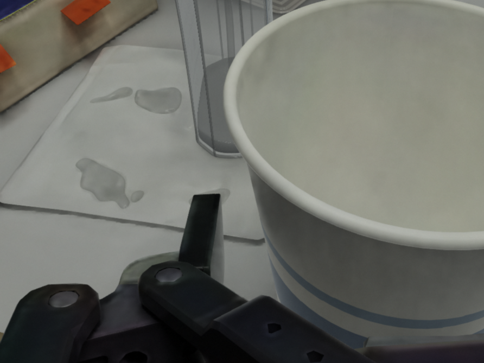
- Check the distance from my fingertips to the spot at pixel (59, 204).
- around 6.1 in
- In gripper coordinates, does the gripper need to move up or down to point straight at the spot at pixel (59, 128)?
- down
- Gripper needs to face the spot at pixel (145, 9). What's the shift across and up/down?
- left by 4.0 in / up by 0.9 in
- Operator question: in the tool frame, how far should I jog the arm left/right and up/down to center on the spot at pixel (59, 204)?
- left by 4.8 in / down by 1.7 in
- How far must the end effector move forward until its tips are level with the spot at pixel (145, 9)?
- around 9.2 in
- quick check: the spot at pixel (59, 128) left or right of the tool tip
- left
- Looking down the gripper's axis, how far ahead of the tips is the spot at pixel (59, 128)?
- around 5.4 in
